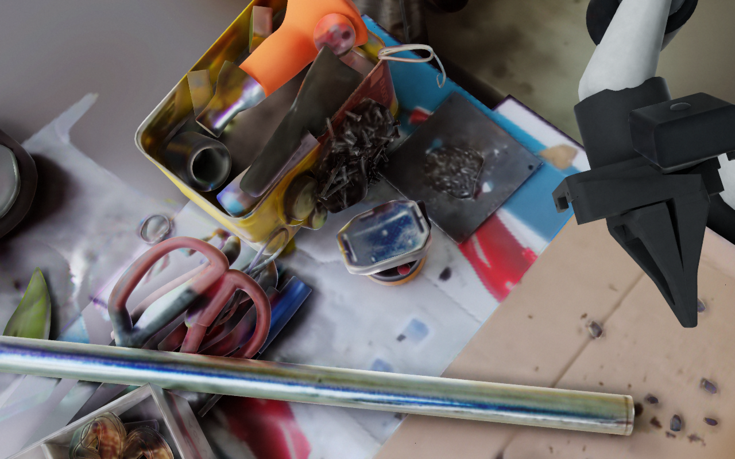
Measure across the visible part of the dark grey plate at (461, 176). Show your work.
Actual size ~ 10.4 cm
Edge pixels: (419, 125), (499, 205)
Apparent size = sqrt((499 - 419)**2 + (205 - 125)**2) = 113 px
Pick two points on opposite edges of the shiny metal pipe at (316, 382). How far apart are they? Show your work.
Actual size ~ 2.9 cm
Edge pixels: (314, 403), (318, 366)
Apparent size = sqrt((318 - 314)**2 + (403 - 366)**2) = 37 px
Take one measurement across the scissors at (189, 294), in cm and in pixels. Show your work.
Actual size ~ 12.8 cm
Edge pixels: (113, 287), (269, 302)
Apparent size = sqrt((269 - 113)**2 + (302 - 287)**2) = 157 px
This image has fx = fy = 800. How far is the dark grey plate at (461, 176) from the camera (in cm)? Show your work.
Distance = focal length * actual size / apparent size = 800 * 10.4 / 113 = 73.6 cm
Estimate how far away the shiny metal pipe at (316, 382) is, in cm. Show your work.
Distance = focal length * actual size / apparent size = 800 * 2.9 / 37 = 62.7 cm
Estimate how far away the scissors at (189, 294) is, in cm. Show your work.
Distance = focal length * actual size / apparent size = 800 * 12.8 / 157 = 65.2 cm
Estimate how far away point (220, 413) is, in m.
0.67
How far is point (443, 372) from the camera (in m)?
0.65
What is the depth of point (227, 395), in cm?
67.1
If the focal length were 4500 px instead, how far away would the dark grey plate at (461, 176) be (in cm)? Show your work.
Distance = focal length * actual size / apparent size = 4500 * 10.4 / 113 = 414.2 cm
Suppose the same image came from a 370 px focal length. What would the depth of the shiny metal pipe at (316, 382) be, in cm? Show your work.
Distance = focal length * actual size / apparent size = 370 * 2.9 / 37 = 29.0 cm
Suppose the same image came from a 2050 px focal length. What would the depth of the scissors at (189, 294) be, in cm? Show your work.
Distance = focal length * actual size / apparent size = 2050 * 12.8 / 157 = 167.1 cm
